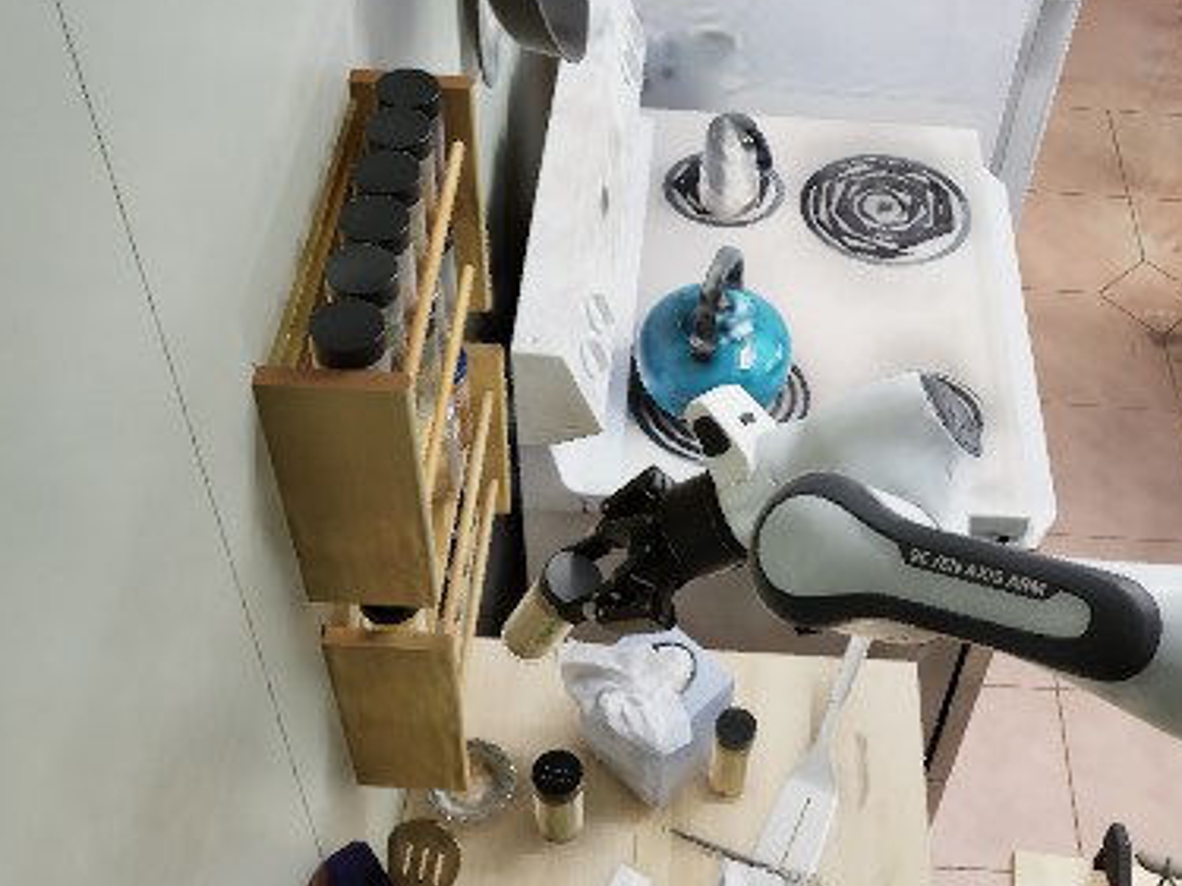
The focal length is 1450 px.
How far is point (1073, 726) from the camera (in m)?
2.64
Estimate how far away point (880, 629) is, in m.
0.93
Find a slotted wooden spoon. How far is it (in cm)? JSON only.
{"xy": [442, 840], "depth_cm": 116.9}
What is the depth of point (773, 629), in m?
1.96
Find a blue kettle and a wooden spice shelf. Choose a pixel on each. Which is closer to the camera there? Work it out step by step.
Blue kettle: at (758, 354), depth ≈ 177.4 cm
Wooden spice shelf: at (319, 439), depth ≈ 91.9 cm
Compare the depths: 91.9 < 177.4
Closer: wooden spice shelf
